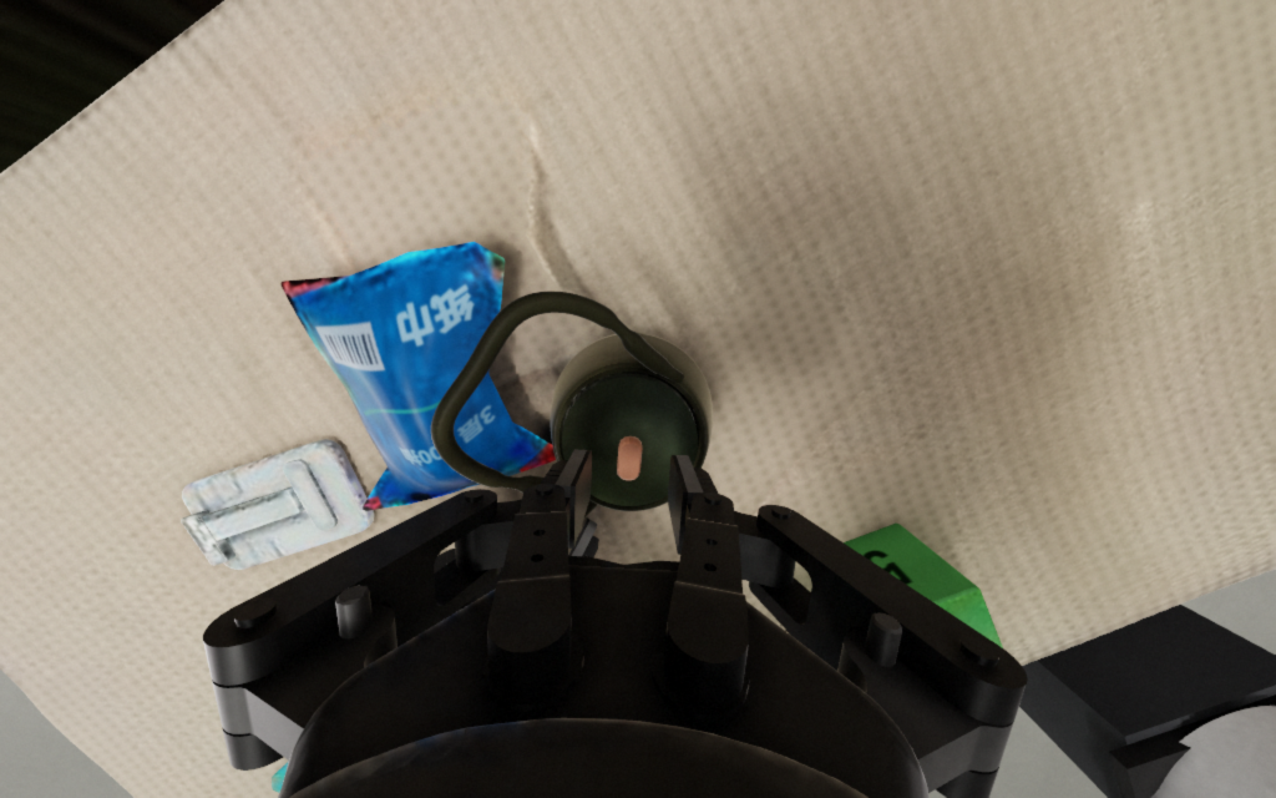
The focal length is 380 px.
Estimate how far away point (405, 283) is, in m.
0.194
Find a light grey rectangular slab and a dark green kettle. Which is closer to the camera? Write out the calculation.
Light grey rectangular slab: pixel (312, 499), depth ≈ 24.6 cm
Dark green kettle: pixel (646, 349), depth ≈ 16.1 cm
Comparison: 16.1 < 24.6
Closer to the camera: dark green kettle
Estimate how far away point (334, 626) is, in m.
0.069
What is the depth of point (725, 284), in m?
0.228
